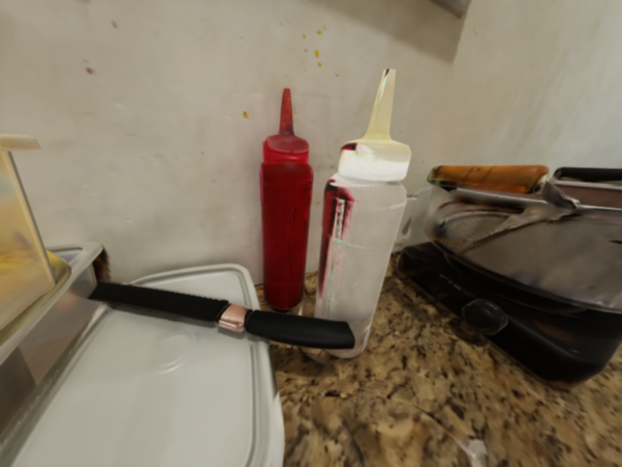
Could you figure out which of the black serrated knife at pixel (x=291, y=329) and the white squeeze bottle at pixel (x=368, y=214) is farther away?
black serrated knife
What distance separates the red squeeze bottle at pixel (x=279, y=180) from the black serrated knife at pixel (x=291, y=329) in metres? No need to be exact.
0.13
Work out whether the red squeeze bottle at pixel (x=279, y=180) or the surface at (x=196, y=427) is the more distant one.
red squeeze bottle at pixel (x=279, y=180)
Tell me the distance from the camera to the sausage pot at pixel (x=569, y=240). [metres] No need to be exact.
0.16
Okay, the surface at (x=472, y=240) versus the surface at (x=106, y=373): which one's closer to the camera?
surface at (x=106, y=373)
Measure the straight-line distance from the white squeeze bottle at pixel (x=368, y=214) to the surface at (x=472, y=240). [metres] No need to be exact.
0.18
